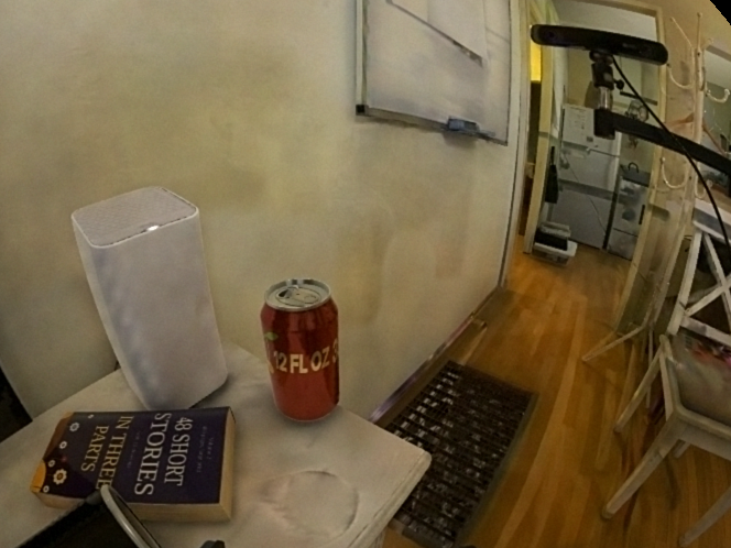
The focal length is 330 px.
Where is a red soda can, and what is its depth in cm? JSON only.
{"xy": [294, 303], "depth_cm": 25.6}
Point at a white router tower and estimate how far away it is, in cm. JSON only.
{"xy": [153, 286], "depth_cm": 23.6}
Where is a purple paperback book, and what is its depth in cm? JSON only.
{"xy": [177, 464], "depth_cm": 22.0}
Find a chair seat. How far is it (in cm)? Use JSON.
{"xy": [699, 375], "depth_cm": 54.5}
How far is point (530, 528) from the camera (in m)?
0.743
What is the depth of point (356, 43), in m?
0.525
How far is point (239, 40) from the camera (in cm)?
35.9
